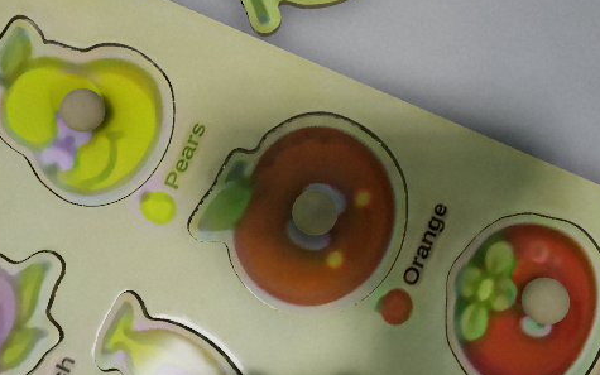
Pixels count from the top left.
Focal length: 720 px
Q1. Give an estimate of the distance between pixel [389, 298] and pixel [404, 187]. I need it in centimeters. Tell me briefly.
A1. The distance is about 3.3 cm.

Q2. What's the distance to pixel [389, 298] from the camera position in centimeters? Tell me briefly.
A2. Looks like 21.0 cm.

Q3. what's the real distance pixel [143, 57] to pixel [377, 96]
I need it in centimeters. Tell me briefly.
A3. My estimate is 7.2 cm.

